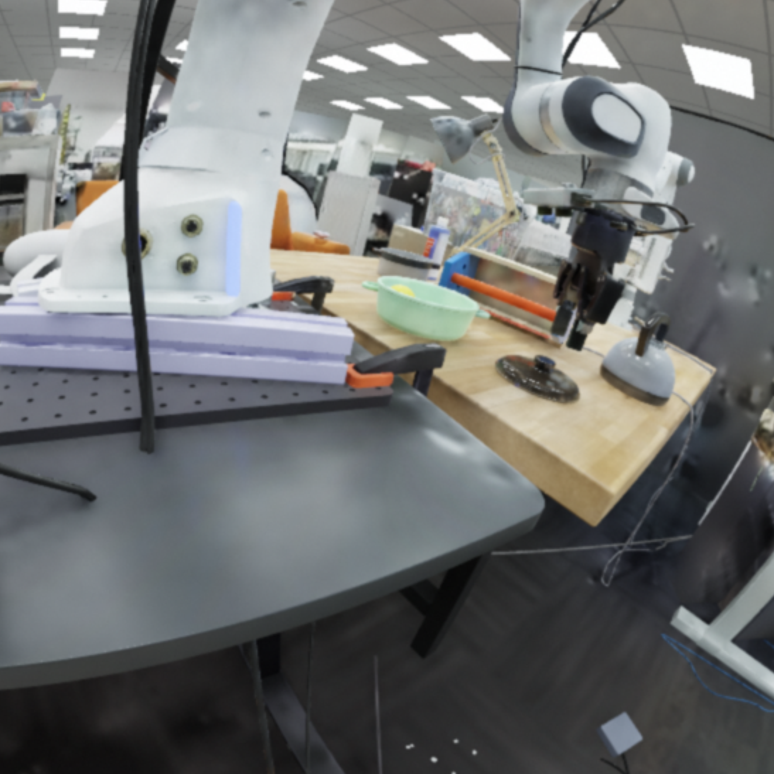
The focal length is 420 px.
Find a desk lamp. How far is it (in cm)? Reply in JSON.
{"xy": [450, 136], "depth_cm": 97.6}
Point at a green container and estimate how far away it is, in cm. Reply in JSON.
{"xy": [446, 309], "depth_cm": 54.7}
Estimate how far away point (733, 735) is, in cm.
75.6
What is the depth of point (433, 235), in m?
0.996
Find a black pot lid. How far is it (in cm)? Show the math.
Position in the image: (544, 375)
Endpoints: (501, 356), (579, 396)
Size in the image = √((579 - 501)² + (396 - 356)²) = 88 px
Real size ≈ 11.8 cm
Depth = focal length · real size / size in the image = 420 · 11.8 / 88 = 56.3 cm
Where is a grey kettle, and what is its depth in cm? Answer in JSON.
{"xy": [640, 371], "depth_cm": 60.9}
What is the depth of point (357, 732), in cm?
70.7
